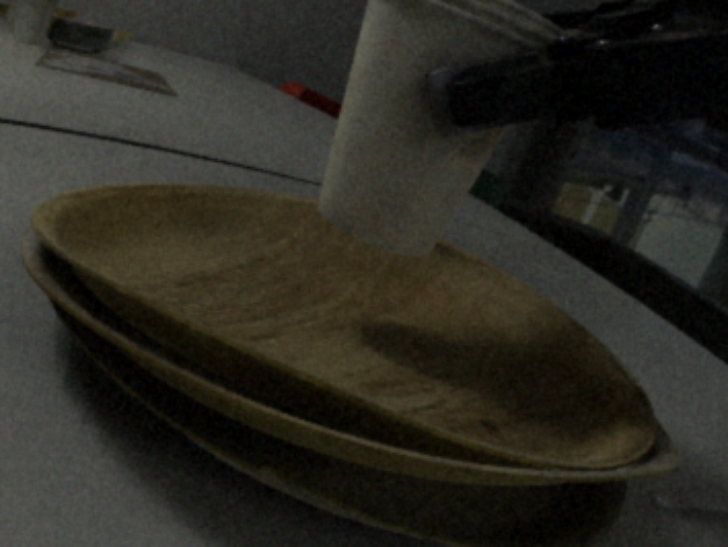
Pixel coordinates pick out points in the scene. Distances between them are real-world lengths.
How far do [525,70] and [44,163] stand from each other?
35.7 centimetres

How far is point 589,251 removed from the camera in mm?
2057

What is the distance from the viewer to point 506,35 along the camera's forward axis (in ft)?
0.680

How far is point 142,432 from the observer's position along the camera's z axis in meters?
0.204

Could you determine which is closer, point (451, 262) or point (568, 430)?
point (568, 430)

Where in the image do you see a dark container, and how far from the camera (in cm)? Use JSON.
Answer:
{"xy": [66, 35], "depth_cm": 115.5}

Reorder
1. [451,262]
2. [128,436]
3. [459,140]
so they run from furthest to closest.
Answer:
1. [451,262]
2. [459,140]
3. [128,436]

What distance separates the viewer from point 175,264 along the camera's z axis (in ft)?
0.938

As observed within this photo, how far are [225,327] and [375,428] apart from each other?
0.285 ft

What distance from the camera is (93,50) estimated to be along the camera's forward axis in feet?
3.940

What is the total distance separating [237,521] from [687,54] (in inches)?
7.42

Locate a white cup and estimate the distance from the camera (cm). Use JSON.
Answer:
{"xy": [385, 192], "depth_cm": 23.7}

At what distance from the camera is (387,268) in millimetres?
365

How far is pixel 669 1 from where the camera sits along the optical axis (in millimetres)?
224

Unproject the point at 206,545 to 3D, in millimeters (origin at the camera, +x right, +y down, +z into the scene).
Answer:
(-41, 71, 168)

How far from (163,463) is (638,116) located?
175 millimetres

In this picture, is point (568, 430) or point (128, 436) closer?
point (128, 436)

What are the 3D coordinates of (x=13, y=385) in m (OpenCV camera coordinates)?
(-0.112, 0.033, 0.199)

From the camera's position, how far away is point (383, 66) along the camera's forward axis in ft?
0.732
